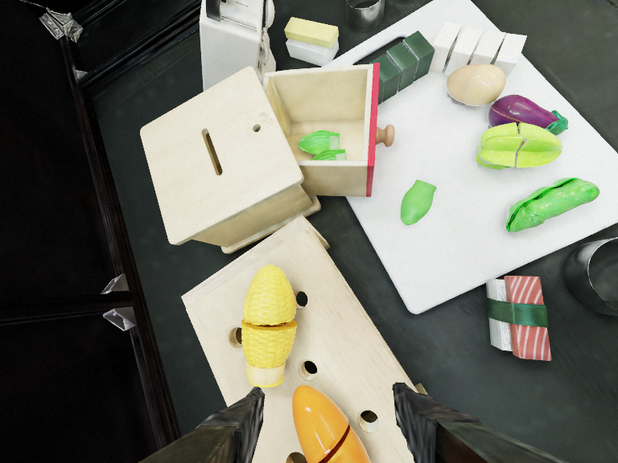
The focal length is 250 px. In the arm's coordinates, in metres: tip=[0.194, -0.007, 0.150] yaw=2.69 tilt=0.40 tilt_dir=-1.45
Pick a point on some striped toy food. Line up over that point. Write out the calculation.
Striped toy food: pixel (509, 333)
Spot straight below the gripper: (346, 342)
Gap right in the picture ≈ 0.152 m
Gap up in the picture ≈ -0.005 m (measured in the arm's xy plane; from this camera angle, the point appears above the landing spot)
Picture right, in the arm's axes = (cos(yaw), sin(yaw)) = (cos(2.69), sin(2.69)) = (-0.900, 0.436)
Picture up, in the arm's axes = (-sin(yaw), cos(yaw)) = (-0.436, -0.900)
Move = gap right × picture right + gap up × picture up = 0.152 × (-0.900, 0.436) + (-0.005) × (-0.436, -0.900) = (-0.135, 0.071) m
Goal = tip + move = (0.194, -0.007) + (-0.135, 0.071) = (0.059, 0.064) m
Distance to move = √((-0.135)² + 0.071²) = 0.153 m
Lined up before moving (within 0.02 m)? 0.153 ≥ 0.02, so no
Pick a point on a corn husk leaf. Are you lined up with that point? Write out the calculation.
Corn husk leaf: pixel (420, 204)
Spot straight below the gripper: (346, 342)
Gap right in the picture ≈ 0.082 m
Gap up in the picture ≈ 0.133 m
Picture right, in the arm's axes = (cos(yaw), sin(yaw)) = (cos(2.69), sin(2.69)) = (-0.900, 0.436)
Picture up, in the arm's axes = (-sin(yaw), cos(yaw)) = (-0.436, -0.900)
Move = gap right × picture right + gap up × picture up = 0.082 × (-0.900, 0.436) + 0.133 × (-0.436, -0.900) = (-0.132, -0.084) m
Goal = tip + move = (0.194, -0.007) + (-0.132, -0.084) = (0.062, -0.091) m
Distance to move = √((-0.132)² + (-0.084)²) = 0.156 m
Lined up (within 0.02 m)? 0.156 ≥ 0.02, so no
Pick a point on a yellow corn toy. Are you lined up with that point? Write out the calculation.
Yellow corn toy: pixel (263, 370)
Spot straight below the gripper: (346, 342)
Gap right in the picture ≈ -0.050 m
Gap up in the picture ≈ -0.013 m
Picture right, in the arm's axes = (cos(yaw), sin(yaw)) = (cos(2.69), sin(2.69)) = (-0.900, 0.436)
Picture up, in the arm's axes = (-sin(yaw), cos(yaw)) = (-0.436, -0.900)
Move = gap right × picture right + gap up × picture up = -0.050 × (-0.900, 0.436) + (-0.013) × (-0.436, -0.900) = (0.051, -0.010) m
Goal = tip + move = (0.194, -0.007) + (0.051, -0.010) = (0.245, -0.017) m
Distance to move = √(0.051² + (-0.010)²) = 0.052 m
Lined up (within 0.02 m)? 0.052 ≥ 0.02, so no
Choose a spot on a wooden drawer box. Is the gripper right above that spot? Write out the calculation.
Wooden drawer box: pixel (241, 142)
Spot straight below the gripper: (346, 342)
Gap right in the picture ≈ -0.102 m
Gap up in the picture ≈ 0.183 m
Picture right, in the arm's axes = (cos(yaw), sin(yaw)) = (cos(2.69), sin(2.69)) = (-0.900, 0.436)
Picture up, in the arm's axes = (-sin(yaw), cos(yaw)) = (-0.436, -0.900)
Move = gap right × picture right + gap up × picture up = -0.102 × (-0.900, 0.436) + 0.183 × (-0.436, -0.900) = (0.012, -0.209) m
Goal = tip + move = (0.194, -0.007) + (0.012, -0.209) = (0.206, -0.216) m
Distance to move = √(0.012² + (-0.209)²) = 0.209 m
Lined up (within 0.02 m)? 0.209 ≥ 0.02, so no
